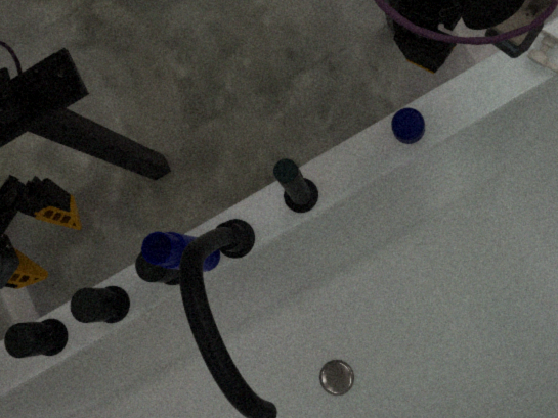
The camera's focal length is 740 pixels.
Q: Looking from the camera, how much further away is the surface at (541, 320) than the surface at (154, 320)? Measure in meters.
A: The surface at (541, 320) sits 0.27 m further back.
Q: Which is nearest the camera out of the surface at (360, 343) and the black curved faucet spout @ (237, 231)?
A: Going with the black curved faucet spout @ (237, 231).
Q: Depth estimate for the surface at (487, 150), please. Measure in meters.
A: It's 1.15 m away.
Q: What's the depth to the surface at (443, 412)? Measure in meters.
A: The surface at (443, 412) sits about 1.40 m away.
